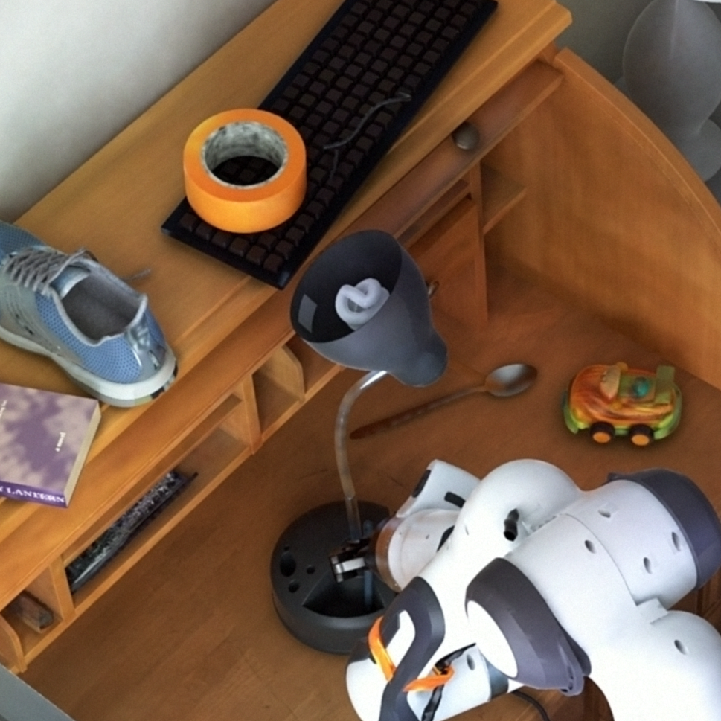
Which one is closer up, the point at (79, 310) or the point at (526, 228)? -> the point at (79, 310)
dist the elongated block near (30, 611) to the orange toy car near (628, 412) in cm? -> 71 centimeters
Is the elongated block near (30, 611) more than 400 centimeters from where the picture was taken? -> no
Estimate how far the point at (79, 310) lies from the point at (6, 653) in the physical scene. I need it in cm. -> 36 centimeters
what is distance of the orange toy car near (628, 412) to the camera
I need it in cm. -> 310 centimeters
